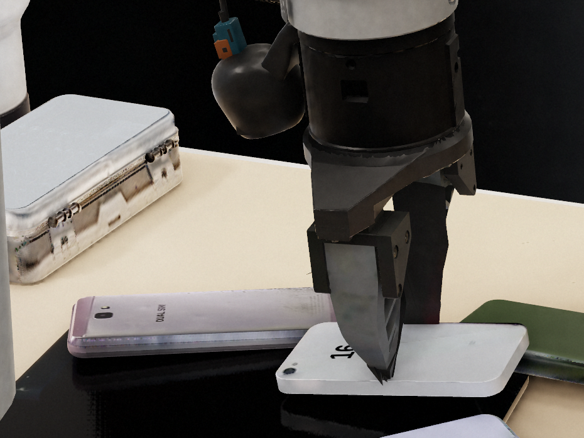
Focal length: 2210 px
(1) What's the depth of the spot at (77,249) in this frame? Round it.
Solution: about 48 inches
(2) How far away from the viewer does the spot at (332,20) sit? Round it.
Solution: about 37 inches
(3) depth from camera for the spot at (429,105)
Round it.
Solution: about 38 inches
